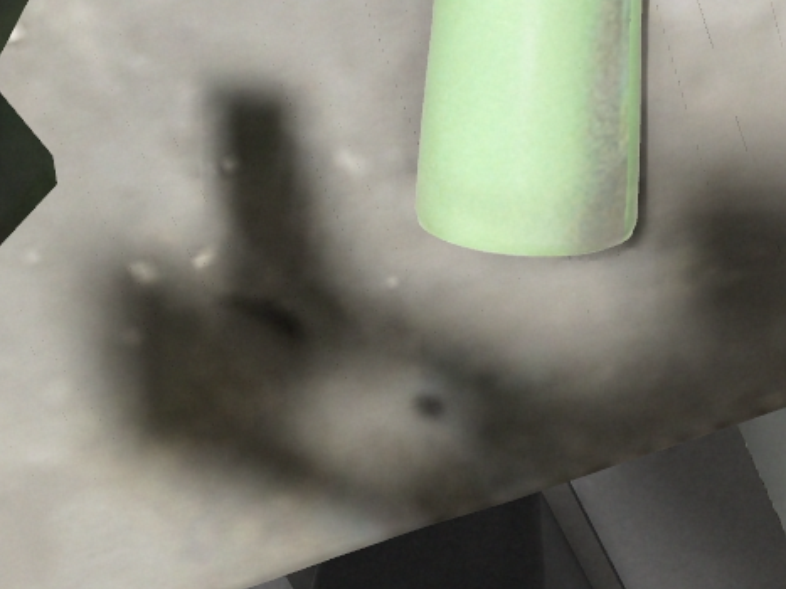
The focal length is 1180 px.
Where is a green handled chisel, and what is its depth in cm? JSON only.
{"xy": [573, 47], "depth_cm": 14.5}
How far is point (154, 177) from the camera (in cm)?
17.9
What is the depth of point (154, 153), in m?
0.178
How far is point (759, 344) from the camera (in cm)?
19.2
